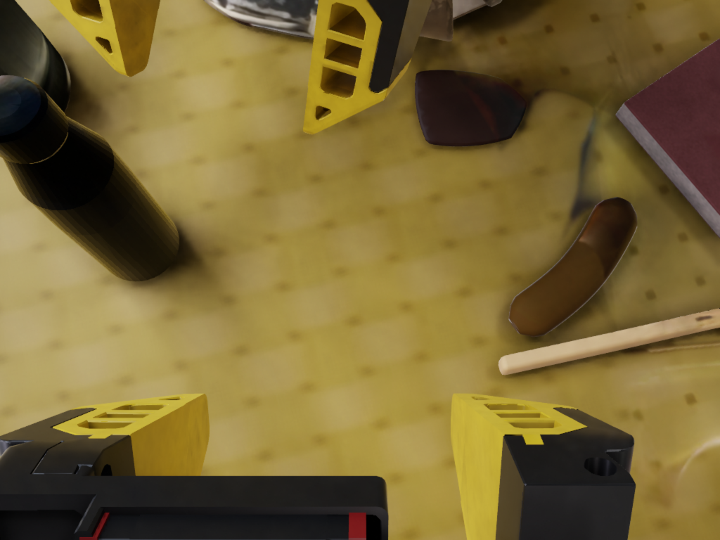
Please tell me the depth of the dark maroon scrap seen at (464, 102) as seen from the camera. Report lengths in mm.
Estimated at 337 mm.
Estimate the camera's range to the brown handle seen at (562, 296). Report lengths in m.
Its depth is about 0.305 m.
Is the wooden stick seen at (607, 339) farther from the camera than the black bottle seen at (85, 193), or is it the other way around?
Looks like the wooden stick.
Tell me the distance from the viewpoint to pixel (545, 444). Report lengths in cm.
About 14.4 cm from the camera.
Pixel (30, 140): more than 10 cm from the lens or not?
Yes
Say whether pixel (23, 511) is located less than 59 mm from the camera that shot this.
No
